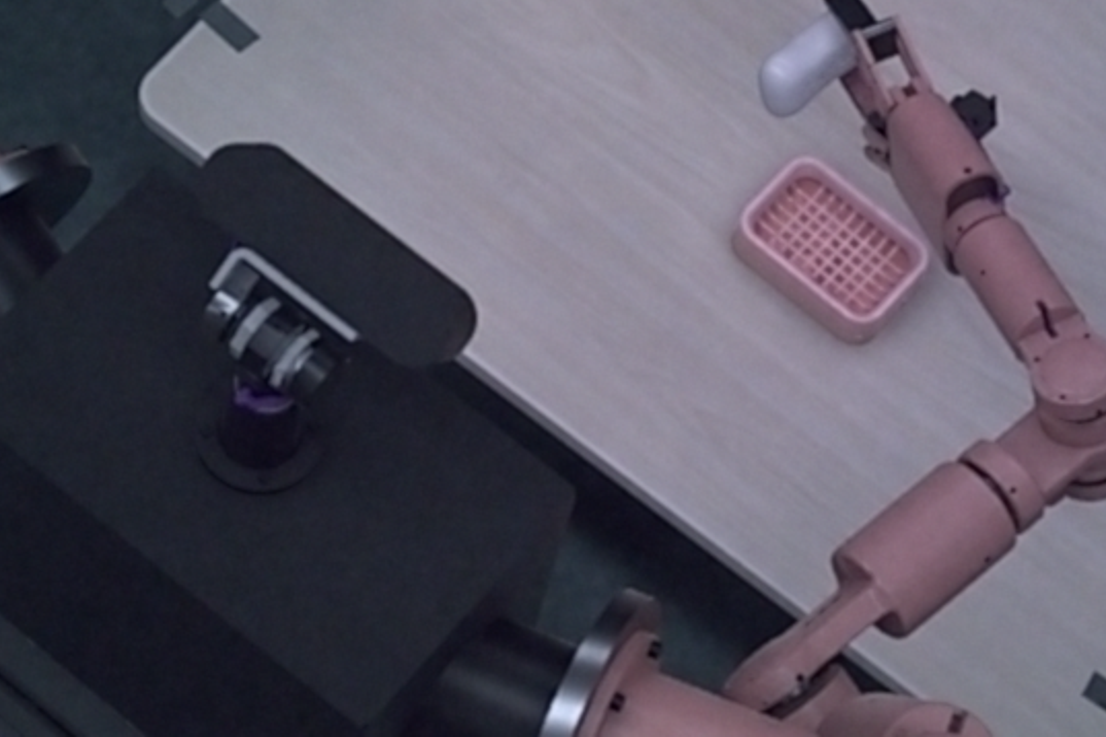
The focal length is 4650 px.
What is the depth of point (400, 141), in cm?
318.5
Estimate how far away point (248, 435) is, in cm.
238.3
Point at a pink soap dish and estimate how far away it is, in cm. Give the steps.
Position in the image: (818, 250)
Edges: (760, 193), (902, 308)
Size in pixels = sqrt((902 - 760)**2 + (308 - 193)**2) = 183 px
Real size ~ 12.5 cm
Depth = focal length * real size / size in pixels = 4650 * 12.5 / 183 = 317.6 cm
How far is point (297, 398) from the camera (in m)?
2.314
